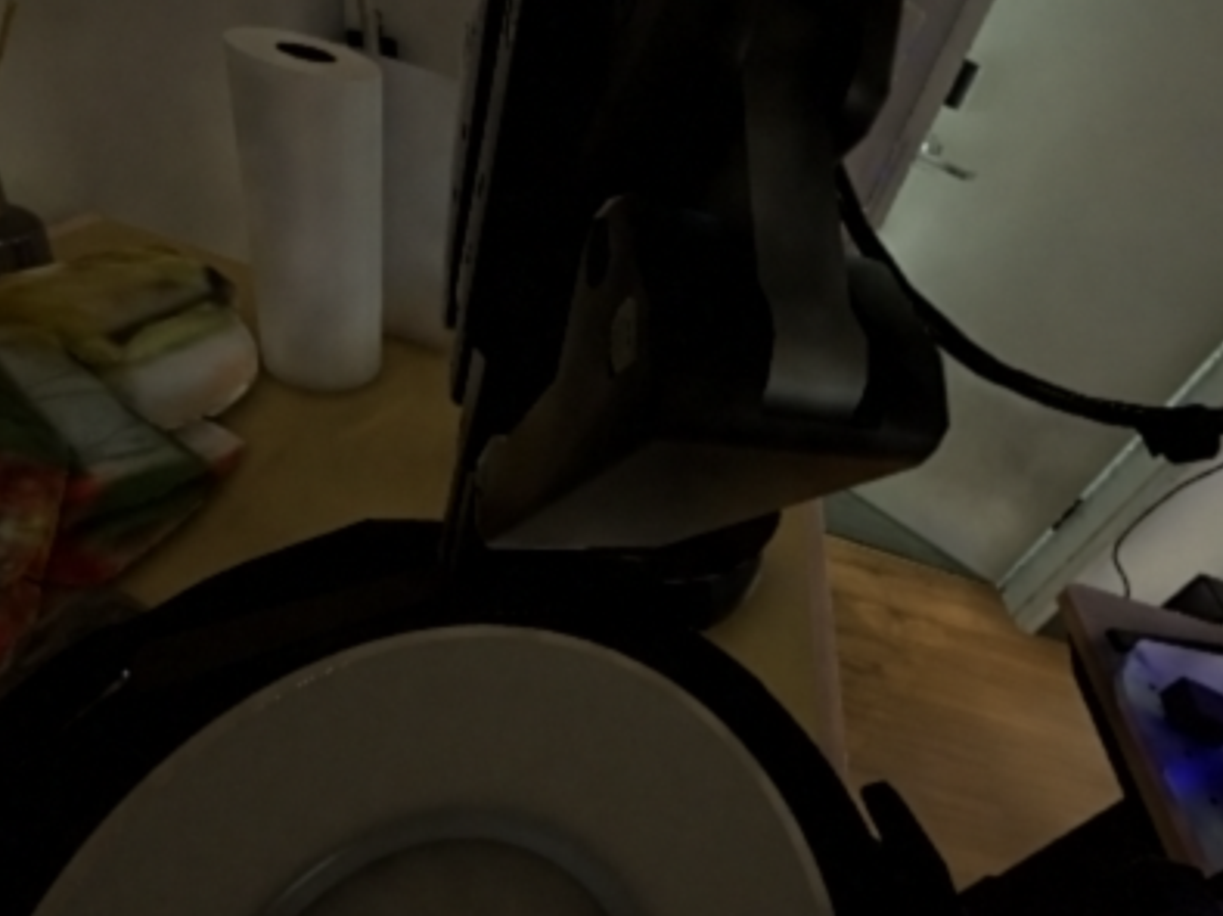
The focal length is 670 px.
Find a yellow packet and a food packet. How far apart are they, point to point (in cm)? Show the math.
Yellow packet: pixel (85, 293), depth ~ 56.2 cm
Food packet: pixel (215, 367), depth ~ 58.4 cm
Difference across the image ~ 11.2 cm
Depth difference = 58.4 - 56.2 = 2.2 cm
Straight-line distance = sqrt(difference across the image**2 + depth difference**2) = sqrt(11.2**2 + 2.2**2) = 11.4 cm
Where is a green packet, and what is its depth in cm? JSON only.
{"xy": [103, 473], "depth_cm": 48.0}
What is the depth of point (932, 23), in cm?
108.9
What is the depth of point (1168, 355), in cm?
156.6
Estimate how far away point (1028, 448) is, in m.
1.820
